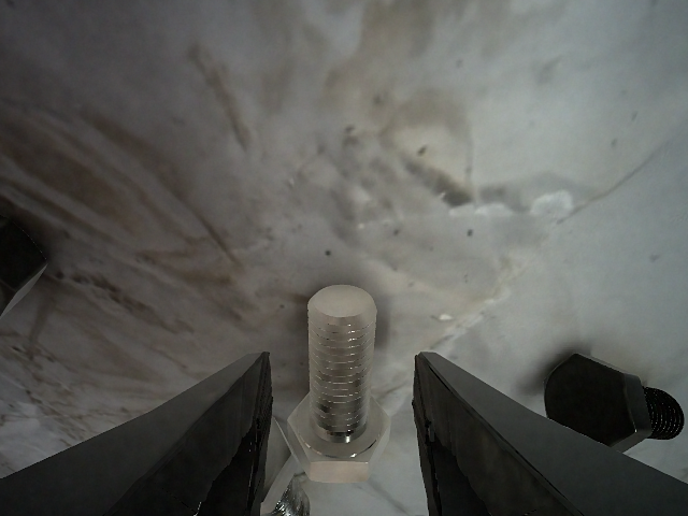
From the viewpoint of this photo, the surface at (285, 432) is 12.7 cm away.
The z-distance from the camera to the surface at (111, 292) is 9.3 cm.
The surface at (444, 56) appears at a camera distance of 6.4 cm.
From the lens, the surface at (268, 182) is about 7.7 cm away.
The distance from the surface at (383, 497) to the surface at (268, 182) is 13.7 cm.
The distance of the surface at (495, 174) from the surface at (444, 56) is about 2.5 cm.
